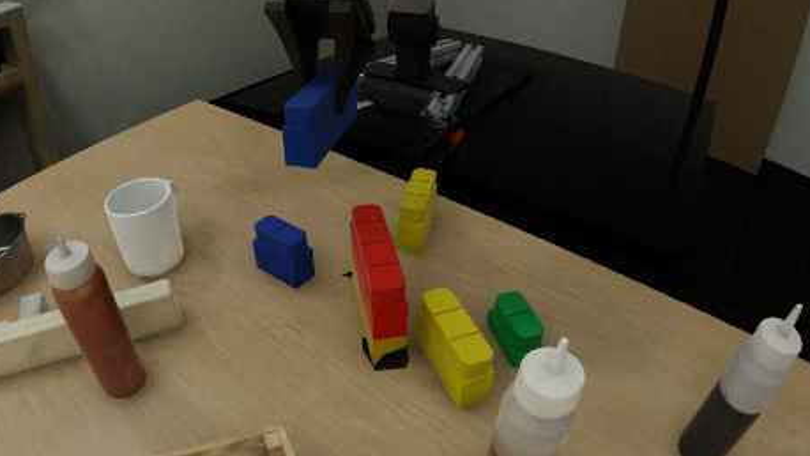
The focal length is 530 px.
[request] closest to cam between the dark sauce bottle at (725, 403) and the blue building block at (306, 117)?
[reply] dark sauce bottle
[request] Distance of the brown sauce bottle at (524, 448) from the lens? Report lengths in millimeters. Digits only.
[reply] 300
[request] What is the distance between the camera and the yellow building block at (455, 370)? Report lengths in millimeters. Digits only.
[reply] 432
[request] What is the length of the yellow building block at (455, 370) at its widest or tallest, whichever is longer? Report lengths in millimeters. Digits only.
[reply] 109
